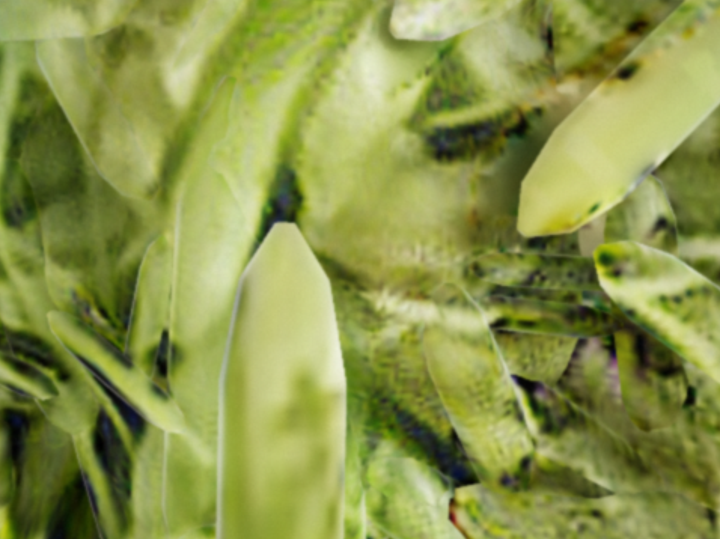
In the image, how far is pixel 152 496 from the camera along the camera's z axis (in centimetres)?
13.7

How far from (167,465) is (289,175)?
0.165 feet

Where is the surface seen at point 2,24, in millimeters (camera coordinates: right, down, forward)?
(-54, -37, 129)

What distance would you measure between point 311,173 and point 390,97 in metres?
0.016

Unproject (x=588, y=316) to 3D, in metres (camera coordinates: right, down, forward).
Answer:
(0.032, 0.007, 0.127)

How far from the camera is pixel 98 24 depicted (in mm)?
121

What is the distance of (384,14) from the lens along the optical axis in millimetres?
119

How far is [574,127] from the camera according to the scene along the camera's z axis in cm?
11.5

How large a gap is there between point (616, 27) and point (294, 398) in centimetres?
8.5

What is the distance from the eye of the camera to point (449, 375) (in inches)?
4.96

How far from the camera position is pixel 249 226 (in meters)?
0.119

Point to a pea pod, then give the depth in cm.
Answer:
(277, 511), 8.7 cm

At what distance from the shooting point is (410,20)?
11.5 centimetres

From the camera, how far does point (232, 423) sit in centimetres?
8.7

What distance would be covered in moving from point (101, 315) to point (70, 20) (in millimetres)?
45

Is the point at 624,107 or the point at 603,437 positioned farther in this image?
the point at 603,437

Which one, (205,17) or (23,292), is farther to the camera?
(23,292)
